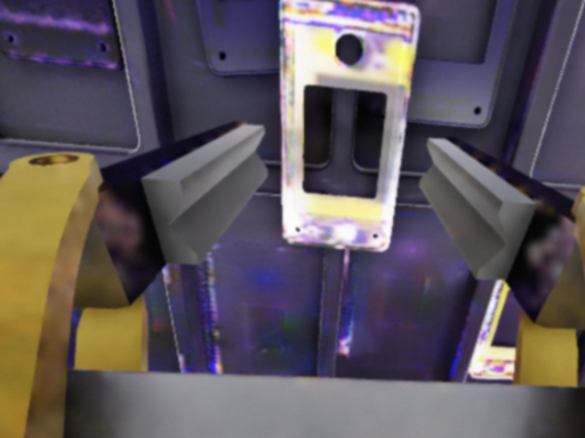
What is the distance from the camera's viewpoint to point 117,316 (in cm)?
6.2

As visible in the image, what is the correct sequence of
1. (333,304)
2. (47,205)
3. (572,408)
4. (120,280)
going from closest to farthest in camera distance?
(572,408) < (47,205) < (120,280) < (333,304)

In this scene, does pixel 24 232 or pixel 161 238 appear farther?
pixel 161 238

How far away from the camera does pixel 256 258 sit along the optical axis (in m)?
0.180

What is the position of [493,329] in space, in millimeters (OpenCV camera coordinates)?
(130, 71, 159)

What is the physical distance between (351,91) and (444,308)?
0.452 ft

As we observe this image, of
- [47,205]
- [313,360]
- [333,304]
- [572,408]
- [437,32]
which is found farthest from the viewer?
[313,360]

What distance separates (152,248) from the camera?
7.0cm

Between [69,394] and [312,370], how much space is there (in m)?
0.206

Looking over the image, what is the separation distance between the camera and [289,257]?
0.578 feet

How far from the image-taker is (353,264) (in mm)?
170

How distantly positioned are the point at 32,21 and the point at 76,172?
0.146 meters

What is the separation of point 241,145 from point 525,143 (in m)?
0.125

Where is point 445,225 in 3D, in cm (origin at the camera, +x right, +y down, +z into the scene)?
(5.0, 0.2, 8.5)

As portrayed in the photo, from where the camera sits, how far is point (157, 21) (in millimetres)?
151

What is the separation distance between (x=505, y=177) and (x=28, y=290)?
0.084 metres

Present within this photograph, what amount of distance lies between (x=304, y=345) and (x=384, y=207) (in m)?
0.114

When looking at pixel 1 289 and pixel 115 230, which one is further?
pixel 115 230

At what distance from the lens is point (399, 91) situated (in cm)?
12.1

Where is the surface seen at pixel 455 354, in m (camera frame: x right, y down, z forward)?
(0.106, 0.088, 0.164)

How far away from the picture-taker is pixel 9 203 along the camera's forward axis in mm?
41

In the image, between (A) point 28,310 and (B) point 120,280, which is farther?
(B) point 120,280

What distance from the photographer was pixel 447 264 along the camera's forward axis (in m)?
0.158
